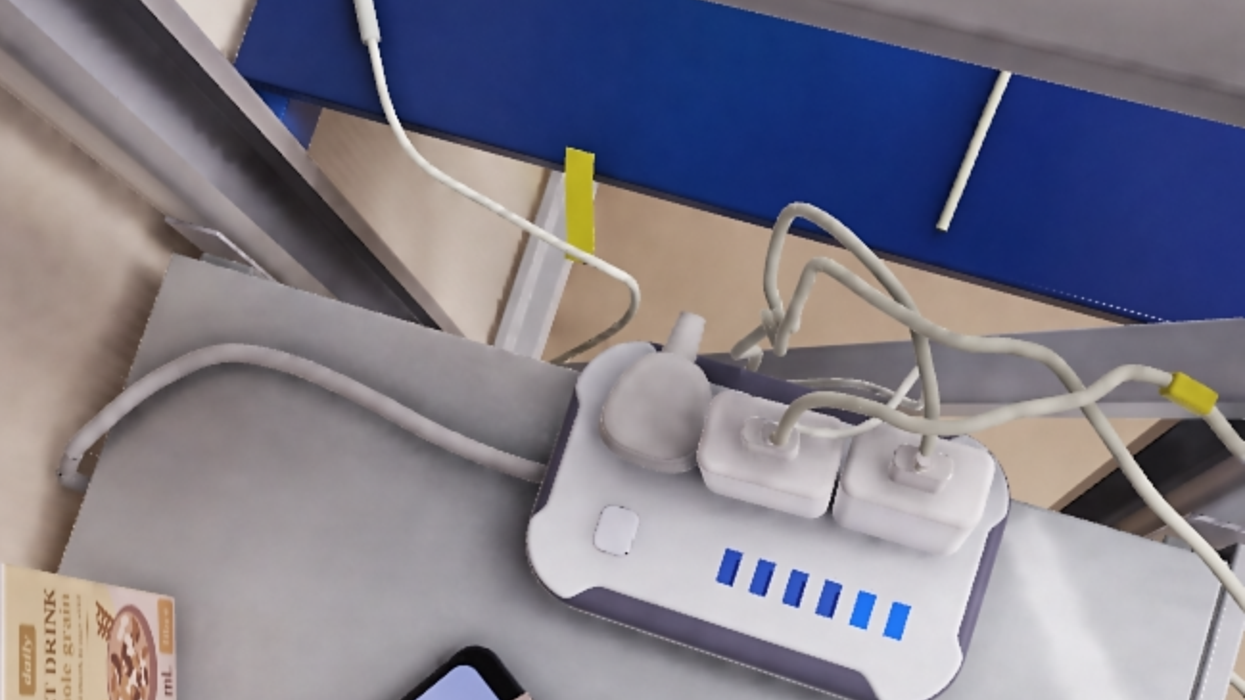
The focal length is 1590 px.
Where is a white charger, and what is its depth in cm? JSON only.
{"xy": [731, 468], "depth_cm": 46.9}
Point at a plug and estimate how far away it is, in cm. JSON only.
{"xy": [668, 422], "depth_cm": 51.2}
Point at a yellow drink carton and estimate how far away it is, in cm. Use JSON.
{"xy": [39, 653], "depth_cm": 46.8}
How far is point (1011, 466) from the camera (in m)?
1.228
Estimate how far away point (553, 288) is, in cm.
118.2
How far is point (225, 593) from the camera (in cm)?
57.6
